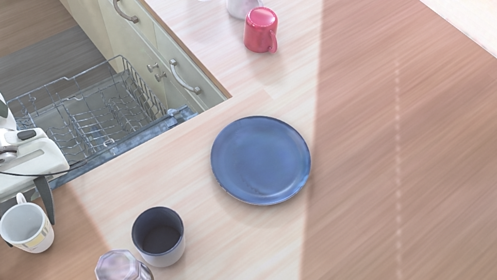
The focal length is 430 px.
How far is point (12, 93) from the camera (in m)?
2.06
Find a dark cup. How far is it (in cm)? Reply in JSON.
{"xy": [149, 234], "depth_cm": 80.1}
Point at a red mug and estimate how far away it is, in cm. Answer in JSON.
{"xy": [258, 22], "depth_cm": 100.7}
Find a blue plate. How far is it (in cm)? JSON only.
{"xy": [281, 159], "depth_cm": 90.7}
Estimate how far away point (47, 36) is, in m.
2.26
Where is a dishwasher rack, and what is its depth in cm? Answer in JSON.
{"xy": [101, 138], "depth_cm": 131.6}
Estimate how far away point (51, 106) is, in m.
1.43
